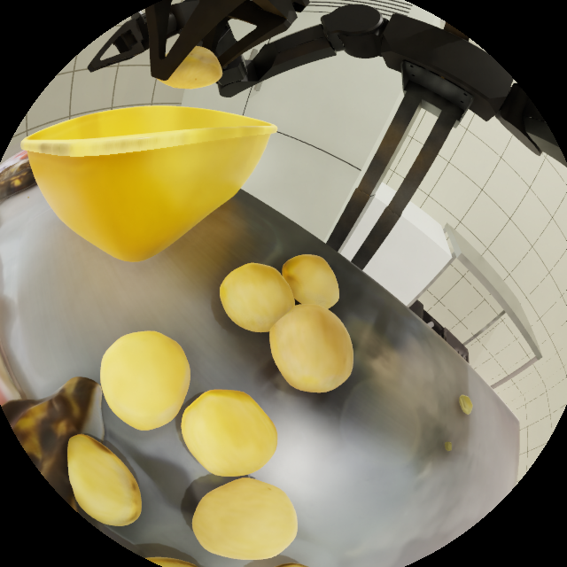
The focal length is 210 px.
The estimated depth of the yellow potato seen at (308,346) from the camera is 9 centimetres.
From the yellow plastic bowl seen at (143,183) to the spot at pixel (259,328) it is 9 centimetres.
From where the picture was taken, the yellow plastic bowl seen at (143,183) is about 7 centimetres away.
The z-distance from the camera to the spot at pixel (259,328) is 11 centimetres.
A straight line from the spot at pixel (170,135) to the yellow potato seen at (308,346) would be 11 centimetres long.
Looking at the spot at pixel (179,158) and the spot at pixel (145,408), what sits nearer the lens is the spot at pixel (145,408).
